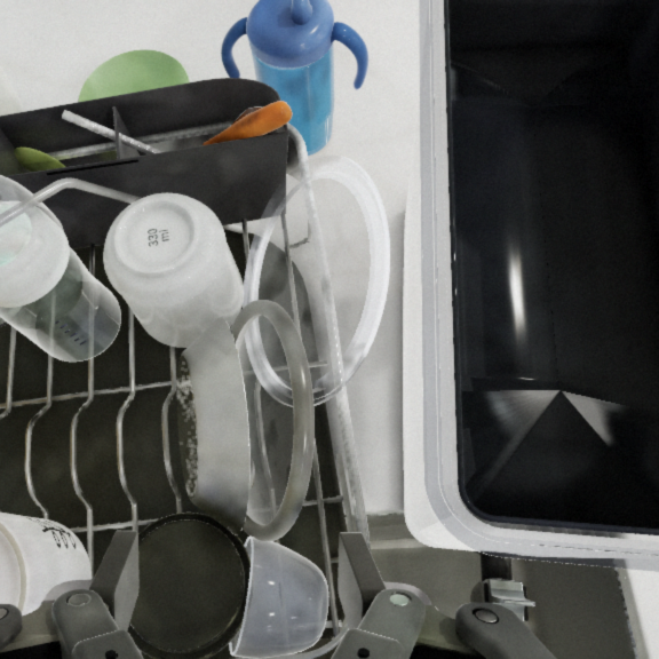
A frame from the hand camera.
* **distance, fingertips to the translucent cup at (290,590) (metres):** 0.152
* **distance, fingertips to the surface at (243,500) (metres):** 0.132
* **distance, fingertips to the surface at (514,587) (metres):** 0.244
* **distance, fingertips to the surface at (130,200) (metres):** 0.271
